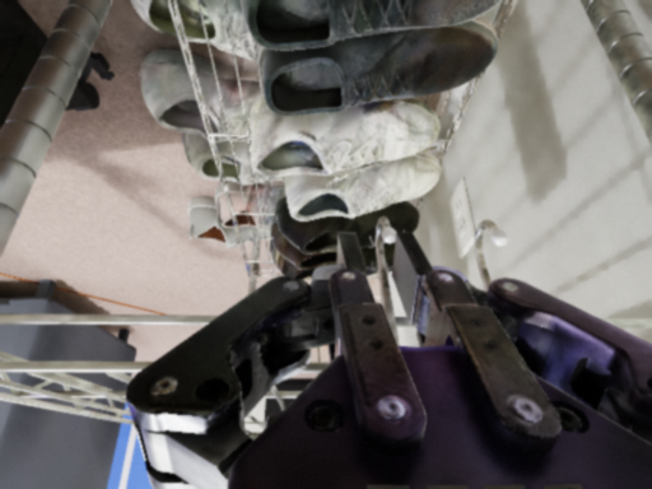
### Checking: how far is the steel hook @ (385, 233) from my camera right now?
16.3 cm

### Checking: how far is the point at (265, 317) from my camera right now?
10.6 cm

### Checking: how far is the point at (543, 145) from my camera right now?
43.9 cm

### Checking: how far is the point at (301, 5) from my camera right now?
42.9 cm

